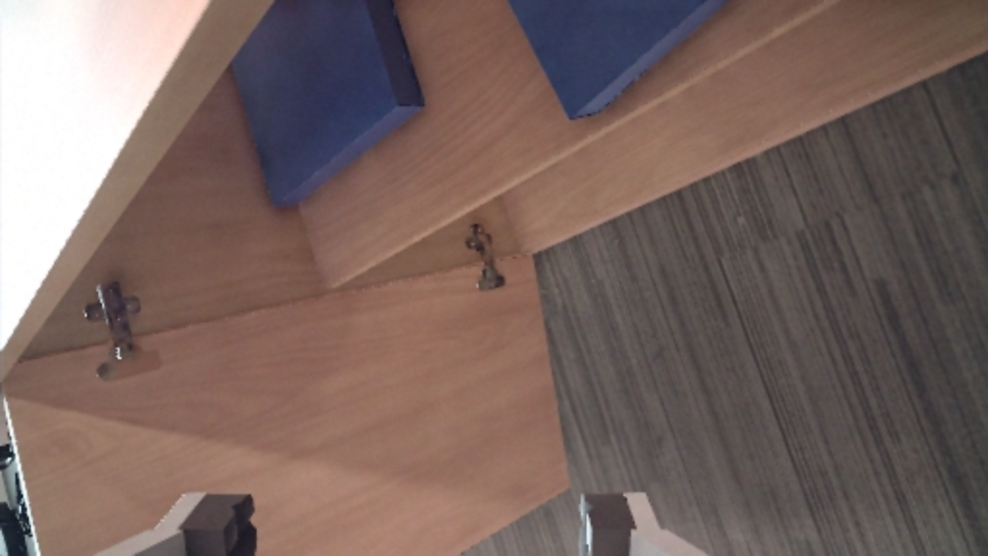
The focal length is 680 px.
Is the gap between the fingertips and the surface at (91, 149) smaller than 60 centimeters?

yes

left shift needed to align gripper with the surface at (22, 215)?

yes

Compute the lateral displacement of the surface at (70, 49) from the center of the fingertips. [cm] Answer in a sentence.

The side offset from the fingertips to the surface at (70, 49) works out to 16.0 centimeters left.

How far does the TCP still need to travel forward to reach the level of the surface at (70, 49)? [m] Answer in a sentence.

Projected onto the approach axis, the distance from the fingertips to the surface at (70, 49) comes to 0.156 meters.

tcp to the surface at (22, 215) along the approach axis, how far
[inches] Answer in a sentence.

The fingertips would draw level with the surface at (22, 215) after a forward move of 10.1 inches.

